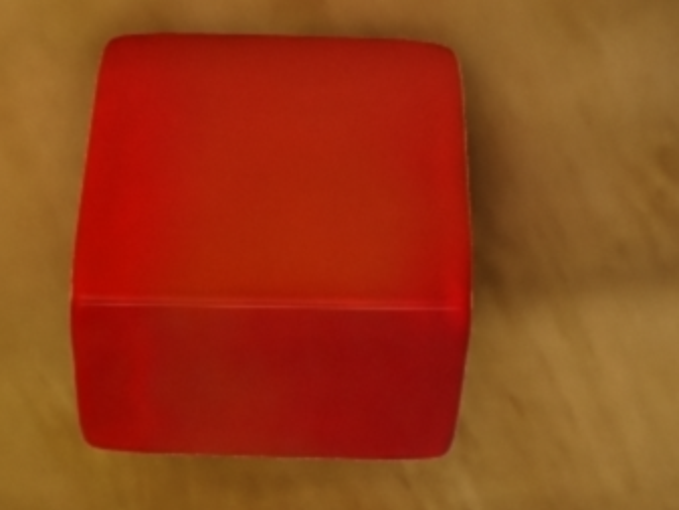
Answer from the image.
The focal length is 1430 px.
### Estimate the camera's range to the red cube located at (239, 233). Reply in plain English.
The distance from the camera to the red cube located at (239, 233) is 5.6 inches.

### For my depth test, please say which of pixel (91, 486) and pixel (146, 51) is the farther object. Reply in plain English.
Between pixel (91, 486) and pixel (146, 51), the one lying at greater depth is pixel (91, 486).

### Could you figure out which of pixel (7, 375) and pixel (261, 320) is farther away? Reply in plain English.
Between pixel (7, 375) and pixel (261, 320), the object deeper in the scene is pixel (7, 375).

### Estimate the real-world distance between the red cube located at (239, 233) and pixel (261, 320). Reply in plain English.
The 3D distance between the red cube located at (239, 233) and pixel (261, 320) comes to 0.4 inches.

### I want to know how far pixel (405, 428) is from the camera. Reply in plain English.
Pixel (405, 428) sits 5.9 inches from the camera.

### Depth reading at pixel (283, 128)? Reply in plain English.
The camera's distance to pixel (283, 128) comes out to 5.9 inches.

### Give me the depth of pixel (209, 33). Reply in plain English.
In this image, the depth of pixel (209, 33) is roughly 6.2 inches.

